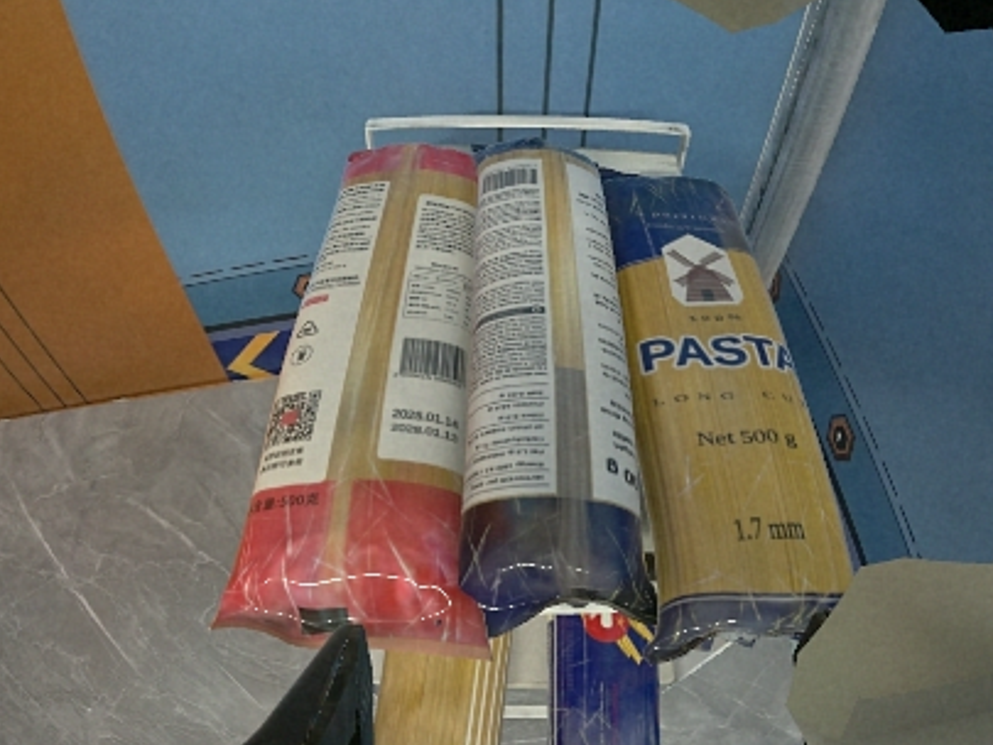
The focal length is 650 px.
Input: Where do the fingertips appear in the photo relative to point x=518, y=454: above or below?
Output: Below
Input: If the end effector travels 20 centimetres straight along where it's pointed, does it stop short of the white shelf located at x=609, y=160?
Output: Yes
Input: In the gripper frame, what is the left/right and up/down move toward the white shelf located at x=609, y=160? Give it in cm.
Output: Right 5.3 centimetres, up 3.9 centimetres
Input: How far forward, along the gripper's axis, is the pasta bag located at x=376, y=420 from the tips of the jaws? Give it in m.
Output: 0.121 metres
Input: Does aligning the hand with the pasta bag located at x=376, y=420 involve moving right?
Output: No
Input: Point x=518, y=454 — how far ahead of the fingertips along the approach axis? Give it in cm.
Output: 10.3 centimetres
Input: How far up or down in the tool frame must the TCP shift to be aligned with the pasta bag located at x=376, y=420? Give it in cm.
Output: Down 2.4 centimetres
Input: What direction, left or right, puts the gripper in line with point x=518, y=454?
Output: Left
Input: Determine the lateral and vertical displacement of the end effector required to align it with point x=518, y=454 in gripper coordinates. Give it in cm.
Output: Left 1.1 centimetres, down 2.6 centimetres
